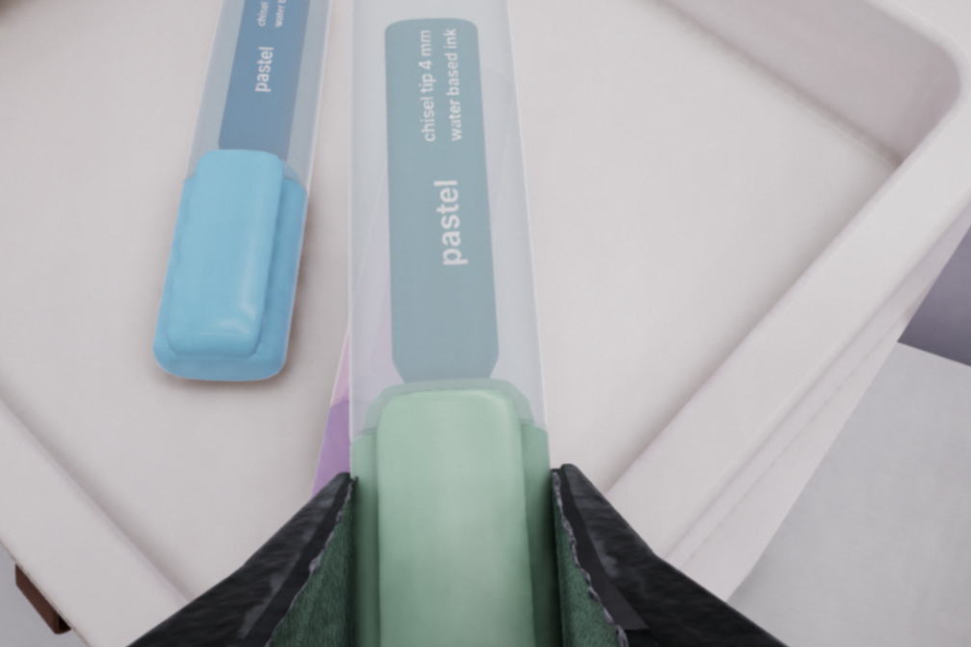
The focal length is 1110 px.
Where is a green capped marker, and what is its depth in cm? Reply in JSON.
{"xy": [416, 27], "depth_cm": 15.9}
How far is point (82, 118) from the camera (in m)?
0.249
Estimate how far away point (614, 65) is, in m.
0.261
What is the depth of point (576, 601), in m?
0.114
